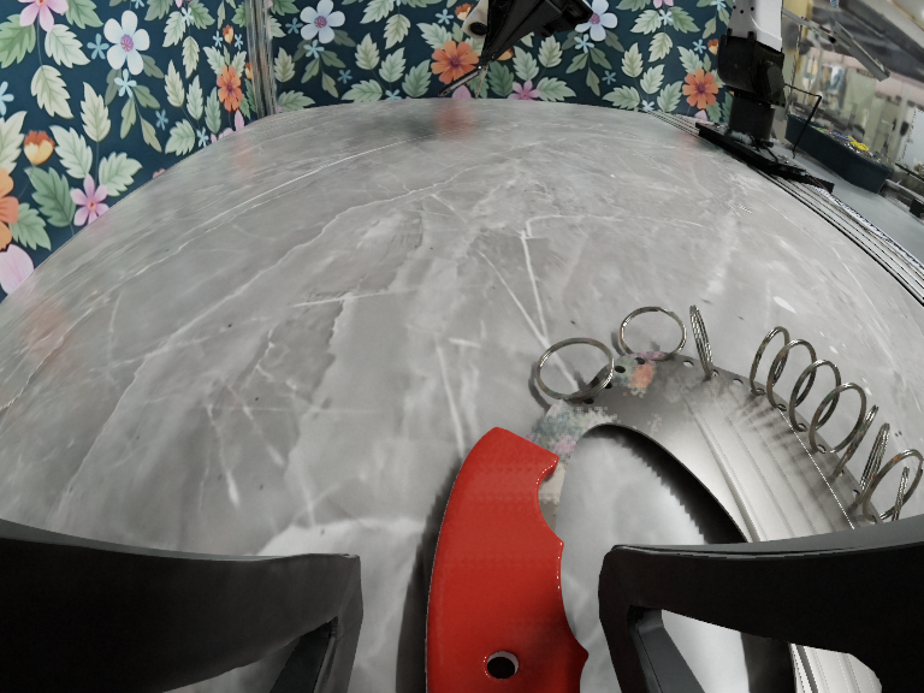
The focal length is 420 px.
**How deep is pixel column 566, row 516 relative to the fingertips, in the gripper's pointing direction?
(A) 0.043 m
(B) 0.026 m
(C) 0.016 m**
(B) 0.026 m

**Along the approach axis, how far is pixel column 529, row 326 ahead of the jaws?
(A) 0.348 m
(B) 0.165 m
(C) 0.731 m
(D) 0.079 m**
(D) 0.079 m

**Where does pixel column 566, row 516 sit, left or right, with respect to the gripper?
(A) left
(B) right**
(B) right

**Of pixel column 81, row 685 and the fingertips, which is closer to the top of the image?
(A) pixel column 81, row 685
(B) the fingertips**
(B) the fingertips

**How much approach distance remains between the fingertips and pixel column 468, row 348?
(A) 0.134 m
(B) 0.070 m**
(B) 0.070 m

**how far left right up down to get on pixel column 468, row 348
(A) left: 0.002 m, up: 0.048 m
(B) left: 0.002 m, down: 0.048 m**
(A) left: 0.002 m, up: 0.048 m

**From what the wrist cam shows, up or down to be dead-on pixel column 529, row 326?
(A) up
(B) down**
(A) up

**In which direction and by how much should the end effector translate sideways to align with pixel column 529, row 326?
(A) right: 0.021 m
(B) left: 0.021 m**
(A) right: 0.021 m

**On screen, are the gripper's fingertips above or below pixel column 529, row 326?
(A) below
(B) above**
(A) below

